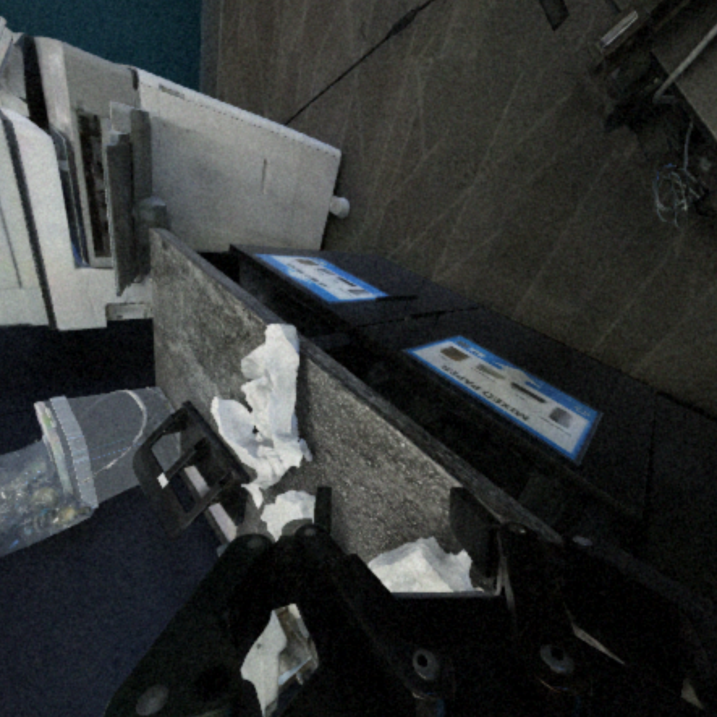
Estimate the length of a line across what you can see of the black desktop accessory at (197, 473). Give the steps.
Physical size ~ 18.5 cm
Edge pixels: (152, 509), (228, 450)
Size in the image = sqrt((228 - 152)**2 + (509 - 450)**2) = 96 px
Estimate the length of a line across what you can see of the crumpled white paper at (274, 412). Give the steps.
Physical size ~ 16.7 cm
Edge pixels: (266, 330), (280, 459)
Size in the image = sqrt((280 - 266)**2 + (459 - 330)**2) = 130 px
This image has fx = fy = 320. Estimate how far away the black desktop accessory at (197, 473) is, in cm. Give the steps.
Distance from the camera = focal length * physical size / size in the image = 320 * 18.5 / 96 = 61.7 cm
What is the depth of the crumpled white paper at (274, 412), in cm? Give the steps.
Distance from the camera = focal length * physical size / size in the image = 320 * 16.7 / 130 = 41.1 cm
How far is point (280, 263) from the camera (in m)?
0.785
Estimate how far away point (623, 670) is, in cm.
6.7
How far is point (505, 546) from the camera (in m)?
0.105
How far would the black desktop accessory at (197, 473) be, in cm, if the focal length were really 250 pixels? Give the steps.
Distance from the camera = focal length * physical size / size in the image = 250 * 18.5 / 96 = 48.2 cm
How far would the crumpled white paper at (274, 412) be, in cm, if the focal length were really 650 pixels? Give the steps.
Distance from the camera = focal length * physical size / size in the image = 650 * 16.7 / 130 = 83.5 cm
